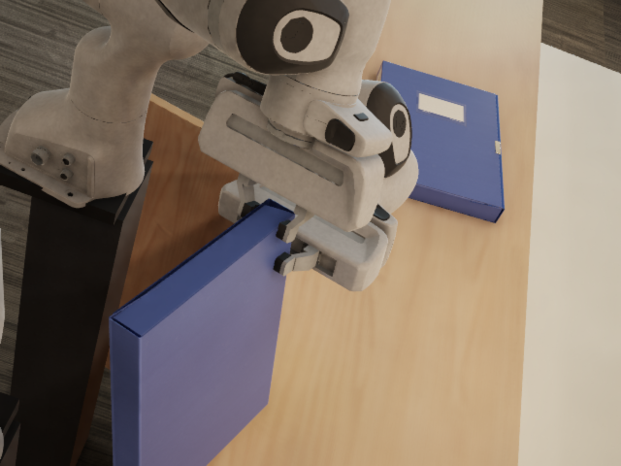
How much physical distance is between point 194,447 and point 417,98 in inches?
35.41

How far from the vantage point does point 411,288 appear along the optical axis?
1.46 m

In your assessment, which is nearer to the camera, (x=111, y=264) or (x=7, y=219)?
(x=111, y=264)

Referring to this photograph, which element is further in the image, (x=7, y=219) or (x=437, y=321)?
(x=7, y=219)

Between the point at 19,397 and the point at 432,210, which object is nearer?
the point at 432,210

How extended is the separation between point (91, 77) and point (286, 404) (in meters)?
0.50

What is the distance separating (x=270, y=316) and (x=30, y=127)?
50.5cm

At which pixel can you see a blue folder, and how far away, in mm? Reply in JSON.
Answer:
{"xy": [165, 379], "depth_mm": 897}

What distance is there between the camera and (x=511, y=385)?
4.544 feet

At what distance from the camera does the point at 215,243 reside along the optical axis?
0.92 meters

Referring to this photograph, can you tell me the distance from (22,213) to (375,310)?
1.38 m

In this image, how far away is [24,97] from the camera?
9.022 ft

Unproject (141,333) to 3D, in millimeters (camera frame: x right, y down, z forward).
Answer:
(-149, 88, 822)

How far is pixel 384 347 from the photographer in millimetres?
1363

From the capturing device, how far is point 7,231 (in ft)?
7.92

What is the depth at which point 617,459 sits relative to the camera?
5.073 feet

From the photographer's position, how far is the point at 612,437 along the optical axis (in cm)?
157.4

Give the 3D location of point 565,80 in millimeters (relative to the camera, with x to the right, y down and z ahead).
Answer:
(618, -371, 2266)
